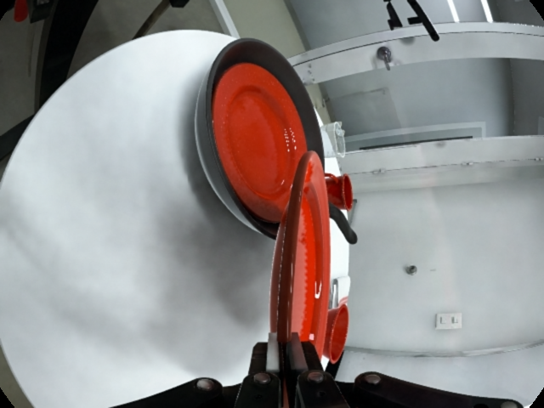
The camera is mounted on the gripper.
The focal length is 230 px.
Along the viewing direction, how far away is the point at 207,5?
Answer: The distance between the lens and the point at 207,5 is 46.3 inches.
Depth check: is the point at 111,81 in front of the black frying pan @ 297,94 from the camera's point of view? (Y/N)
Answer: Y
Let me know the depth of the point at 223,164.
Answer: Along the camera's viewing axis, the point at 223,164 is 9.8 inches out.
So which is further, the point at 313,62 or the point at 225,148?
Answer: Of the point at 313,62 and the point at 225,148, the more distant from the viewpoint is the point at 313,62.
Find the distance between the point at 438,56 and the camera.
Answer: The camera sees the point at 438,56 at a depth of 35.0 inches.
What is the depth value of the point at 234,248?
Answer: The point at 234,248 sits 11.8 inches from the camera.
